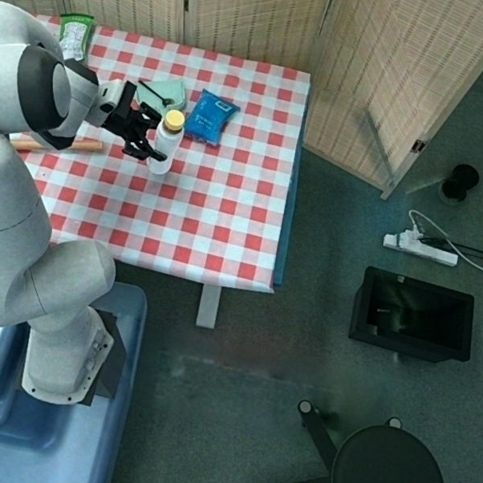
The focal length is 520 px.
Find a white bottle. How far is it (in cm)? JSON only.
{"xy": [170, 140], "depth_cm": 117.4}
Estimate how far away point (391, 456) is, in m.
1.39
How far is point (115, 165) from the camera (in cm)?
137.2
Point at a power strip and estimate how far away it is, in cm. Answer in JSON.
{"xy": [416, 249], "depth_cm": 214.5}
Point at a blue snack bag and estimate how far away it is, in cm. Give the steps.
Location: (201, 123)
Opposite edges: (192, 109), (222, 126)
Apparent size = sqrt((222 - 192)**2 + (126 - 109)**2) = 34 px
True size ~ 9.2 cm
Depth = focal length * true size / apparent size = 520 * 9.2 / 34 = 140.7 cm
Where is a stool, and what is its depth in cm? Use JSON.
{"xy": [366, 477], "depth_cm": 136.7}
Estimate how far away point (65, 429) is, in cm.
151.0
